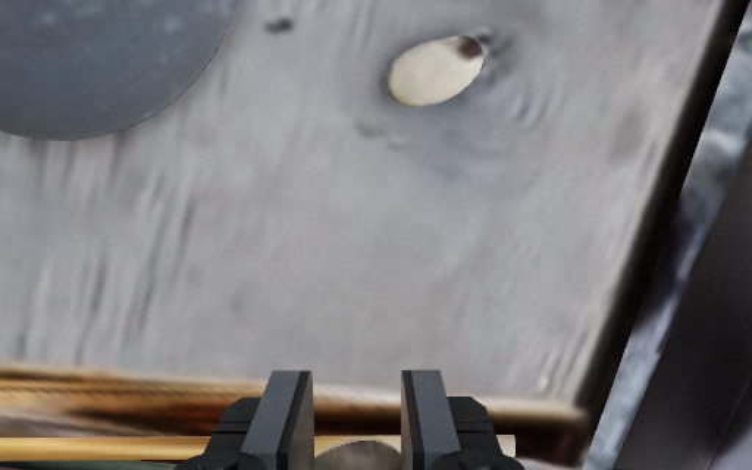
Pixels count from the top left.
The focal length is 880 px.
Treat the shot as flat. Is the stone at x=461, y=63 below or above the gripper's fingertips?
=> above
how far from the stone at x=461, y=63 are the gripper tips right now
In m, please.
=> 0.101 m
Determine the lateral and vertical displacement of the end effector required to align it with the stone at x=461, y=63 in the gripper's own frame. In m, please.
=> right by 0.024 m and up by 0.064 m
